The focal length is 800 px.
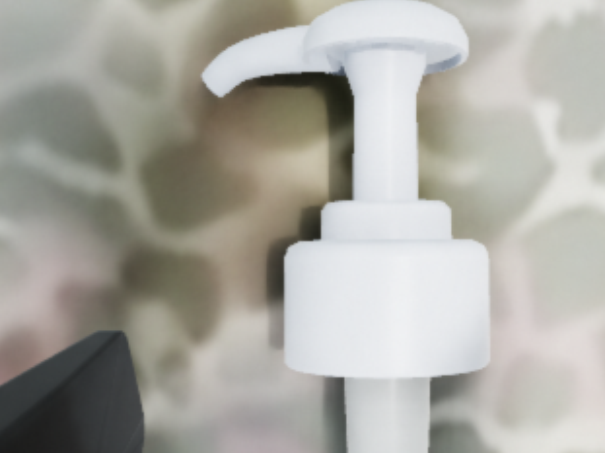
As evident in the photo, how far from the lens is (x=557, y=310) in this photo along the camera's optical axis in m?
0.133

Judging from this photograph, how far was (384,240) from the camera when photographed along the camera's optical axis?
10.6cm

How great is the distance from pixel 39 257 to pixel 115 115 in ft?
0.091

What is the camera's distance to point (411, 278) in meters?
0.104

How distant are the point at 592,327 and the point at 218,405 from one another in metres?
0.066

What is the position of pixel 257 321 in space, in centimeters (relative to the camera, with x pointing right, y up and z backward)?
(-0.8, -1.7, -13.7)

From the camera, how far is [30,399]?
2.45 inches

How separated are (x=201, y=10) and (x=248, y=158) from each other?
27mm

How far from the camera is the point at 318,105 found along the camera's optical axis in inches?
5.55

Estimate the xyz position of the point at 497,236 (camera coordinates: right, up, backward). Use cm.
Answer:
(3.4, -0.2, -13.6)

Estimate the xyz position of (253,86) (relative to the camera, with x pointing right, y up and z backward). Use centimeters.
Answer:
(-0.8, 2.4, -14.2)

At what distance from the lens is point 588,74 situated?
0.138 m

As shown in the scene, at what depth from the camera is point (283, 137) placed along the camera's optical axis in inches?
5.54

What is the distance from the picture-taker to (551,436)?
131 mm

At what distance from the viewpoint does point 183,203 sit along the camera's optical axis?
14.1 centimetres

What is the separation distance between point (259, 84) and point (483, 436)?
0.236ft

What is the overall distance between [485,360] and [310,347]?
0.025m
